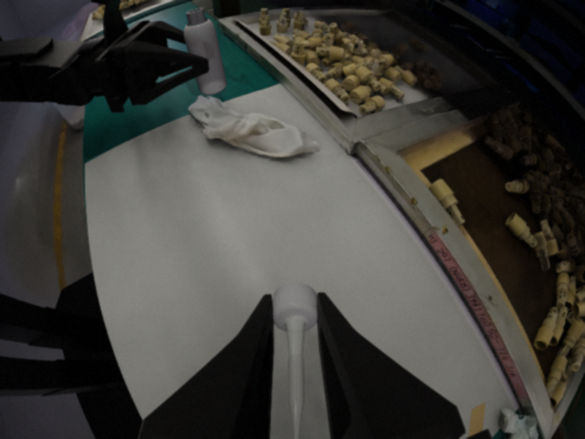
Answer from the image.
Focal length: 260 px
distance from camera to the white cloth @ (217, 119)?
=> Around 25.7 centimeters
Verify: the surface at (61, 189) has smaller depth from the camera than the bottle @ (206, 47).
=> No
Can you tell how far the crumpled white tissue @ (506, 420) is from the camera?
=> Around 13.1 centimeters
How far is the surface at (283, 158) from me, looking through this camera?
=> Around 26.6 centimeters
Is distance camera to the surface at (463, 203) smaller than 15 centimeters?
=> No
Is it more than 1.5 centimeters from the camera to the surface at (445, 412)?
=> Yes
